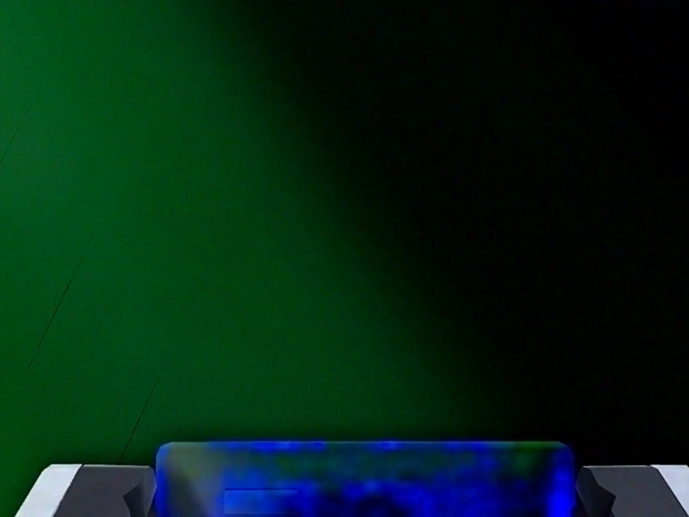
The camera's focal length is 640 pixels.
- What depth does the camera see point column 161, row 267 at in inches? A rough figure will do.
= 4
- In this picture, how far from the camera is point column 480, row 154 in inches? A rough figure will do.
= 4
- depth from camera for point column 288, row 385
Report lengths in inches. A rough figure will do.
= 4
- Report the depth value at point column 20, row 321. Report lengths in inches. A rough figure will do.
= 4
- Work out how far point column 172, row 415 is from the camera's viewpoint. Report lengths in inches. A rough figure will do.
= 4
- From the camera, how far is point column 29, row 325 in inches? A rough figure will do.
= 4
- What distance is there between point column 658, row 275 and point column 172, row 415 in inches? A rough figure will do.
= 3
